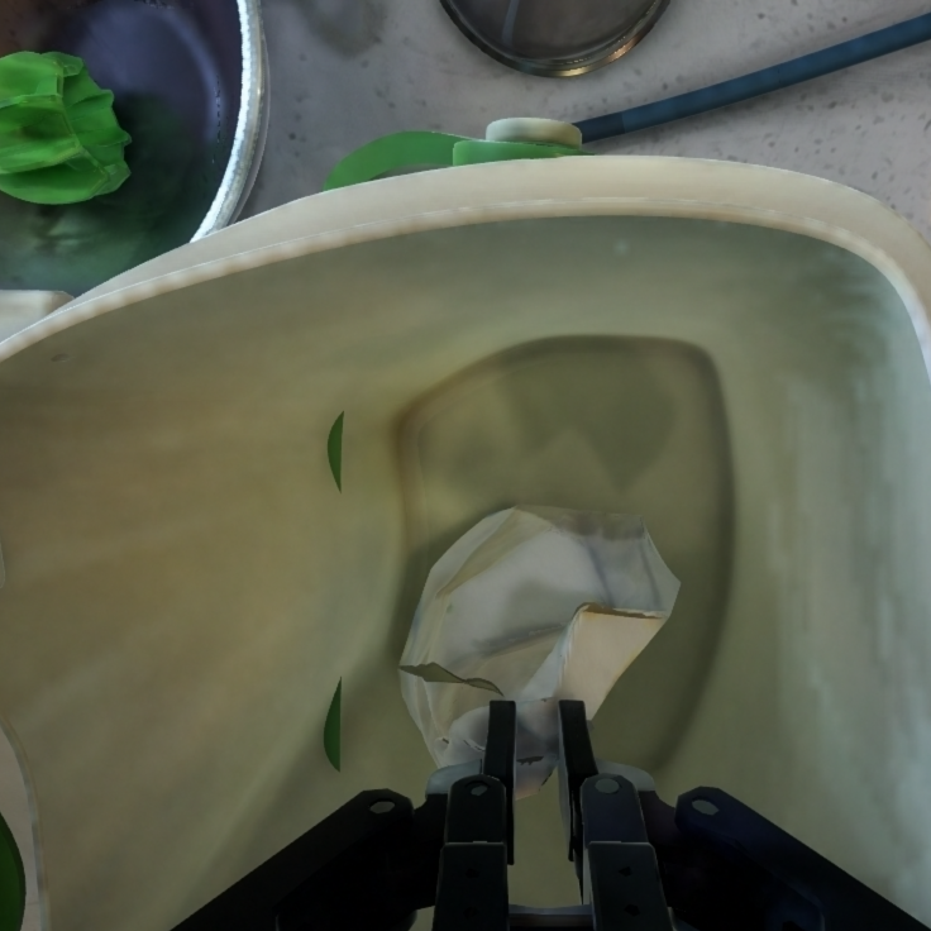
Prompt: Please report the distance between the fingertips and the power cord at [927, 28]. Report lengths in cm. Round it.
Response: 27

Prompt: From the fingertips, how far forward (along the gripper axis) is the green lemon reamer in cm? Round it.
Response: 13

Prompt: What direction, left or right, puts the gripper in line with the green lemon reamer?
Response: left

Prompt: Up or down, going by the wrist camera, to point the end effector at the green lemon reamer?
Response: up

